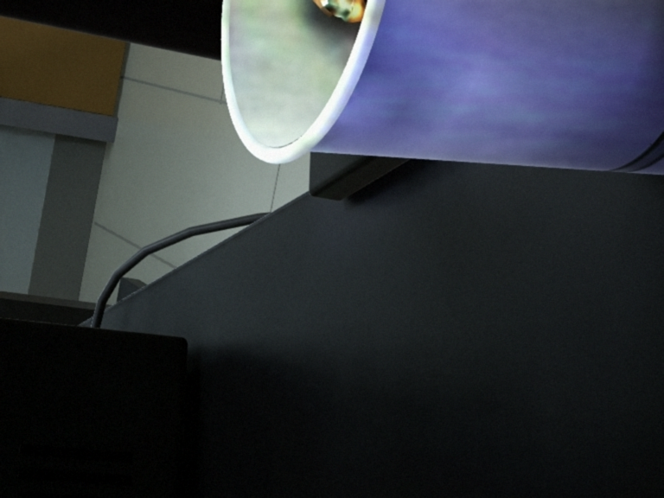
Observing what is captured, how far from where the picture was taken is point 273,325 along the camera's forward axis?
64.9 centimetres

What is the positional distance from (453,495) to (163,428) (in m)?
0.216

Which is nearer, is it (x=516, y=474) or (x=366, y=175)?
(x=516, y=474)

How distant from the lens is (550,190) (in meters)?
0.484

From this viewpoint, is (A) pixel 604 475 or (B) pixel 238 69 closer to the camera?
(B) pixel 238 69

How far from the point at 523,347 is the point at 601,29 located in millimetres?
134

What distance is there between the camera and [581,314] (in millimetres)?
462

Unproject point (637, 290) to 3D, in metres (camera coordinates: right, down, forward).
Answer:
(0.076, 0.010, 0.440)

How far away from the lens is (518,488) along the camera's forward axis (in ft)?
1.575

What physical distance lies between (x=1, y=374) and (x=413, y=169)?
0.675 feet

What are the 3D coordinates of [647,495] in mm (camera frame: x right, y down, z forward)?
(75, 59, 426)

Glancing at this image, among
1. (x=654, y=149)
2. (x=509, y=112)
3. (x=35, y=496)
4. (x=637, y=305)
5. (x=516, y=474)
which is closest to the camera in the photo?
(x=509, y=112)

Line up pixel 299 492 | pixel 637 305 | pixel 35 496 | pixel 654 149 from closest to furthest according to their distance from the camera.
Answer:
pixel 654 149 → pixel 637 305 → pixel 299 492 → pixel 35 496

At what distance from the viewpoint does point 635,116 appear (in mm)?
390

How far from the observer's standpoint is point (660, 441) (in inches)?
16.69

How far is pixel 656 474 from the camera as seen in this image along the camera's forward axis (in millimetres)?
424

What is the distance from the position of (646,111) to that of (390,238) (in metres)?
0.189

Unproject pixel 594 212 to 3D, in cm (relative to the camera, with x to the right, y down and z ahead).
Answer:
(6.8, -1.0, 46.3)

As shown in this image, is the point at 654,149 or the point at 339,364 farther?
the point at 339,364

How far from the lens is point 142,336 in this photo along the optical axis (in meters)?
0.707

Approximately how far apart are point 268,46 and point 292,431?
0.229 metres

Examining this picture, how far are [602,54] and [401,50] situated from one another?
48 mm

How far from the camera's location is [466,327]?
20.37 inches
